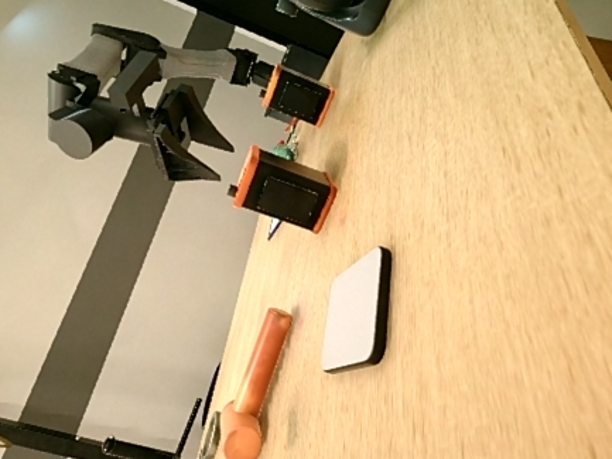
Input: Depth to point (530, 352), please. (Unit: cm) Tell me briefly.
Output: Depth: 12.8 centimetres.
Input: Point (314, 191) — depth (cm)? Tell me briefly.
Output: The camera is 36.7 centimetres from point (314, 191).
Input: Depth estimate for point (403, 150), please. (Unit: cm) Tell me briefly.
Output: 26.2 centimetres from the camera.
